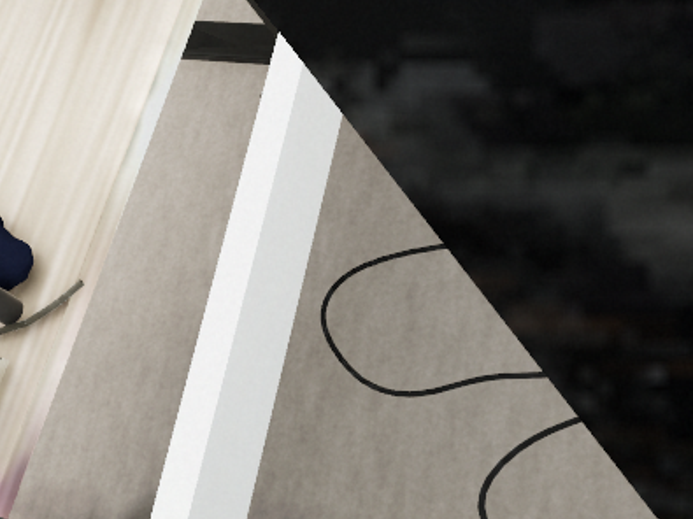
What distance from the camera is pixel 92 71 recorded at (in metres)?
1.382

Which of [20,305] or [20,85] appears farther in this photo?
[20,85]

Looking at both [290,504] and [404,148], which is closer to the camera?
[404,148]

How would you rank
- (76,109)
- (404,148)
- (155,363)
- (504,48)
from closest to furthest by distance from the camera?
(504,48)
(404,148)
(76,109)
(155,363)

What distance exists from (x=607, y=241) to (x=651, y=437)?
0.468 metres

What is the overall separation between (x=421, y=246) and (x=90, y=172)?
79.8 centimetres

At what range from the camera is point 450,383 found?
1.892 m

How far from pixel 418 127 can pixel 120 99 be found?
74.2 centimetres

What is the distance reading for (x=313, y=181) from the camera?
2.290 feet

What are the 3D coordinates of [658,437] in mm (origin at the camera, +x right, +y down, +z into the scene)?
(294, 168, 1170)

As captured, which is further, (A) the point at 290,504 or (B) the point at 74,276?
(A) the point at 290,504

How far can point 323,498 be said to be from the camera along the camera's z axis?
1894mm

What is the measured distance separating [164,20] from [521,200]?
2.436 ft

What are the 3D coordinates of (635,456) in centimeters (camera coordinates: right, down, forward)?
(29.4, 20.1, 126.1)

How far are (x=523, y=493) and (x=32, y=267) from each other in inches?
32.69

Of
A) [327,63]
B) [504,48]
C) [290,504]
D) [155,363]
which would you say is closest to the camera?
[504,48]

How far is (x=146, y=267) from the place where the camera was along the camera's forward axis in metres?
2.213

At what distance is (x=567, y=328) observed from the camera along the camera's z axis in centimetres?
93.6

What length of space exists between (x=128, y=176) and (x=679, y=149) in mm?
805

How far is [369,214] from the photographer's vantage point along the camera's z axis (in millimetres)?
2072

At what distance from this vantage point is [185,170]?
2269mm

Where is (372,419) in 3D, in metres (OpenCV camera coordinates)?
(0.041, 0.252, 1.916)

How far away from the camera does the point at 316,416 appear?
1.956 metres
